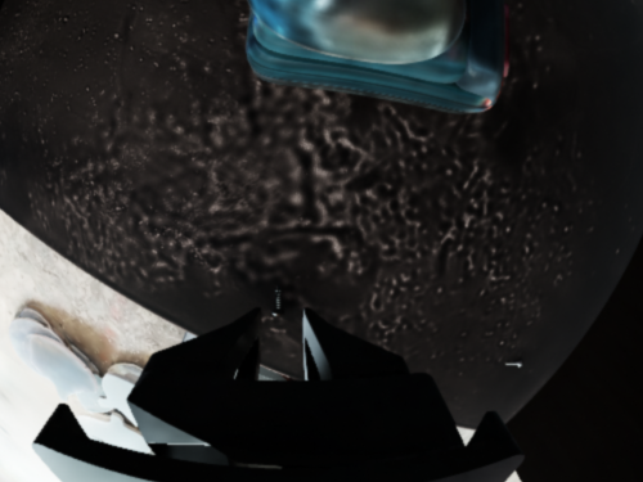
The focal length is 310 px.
sensor-to-point at (x=172, y=447) distance: 65 millimeters
sensor-to-point at (x=427, y=99) distance: 110 millimeters
sensor-to-point at (x=211, y=388) distance: 60 millimeters
sensor-to-point at (x=180, y=468) distance: 40 millimeters
sensor-to-point at (x=499, y=61) distance: 85 millimeters
sensor-to-point at (x=149, y=404) distance: 53 millimeters
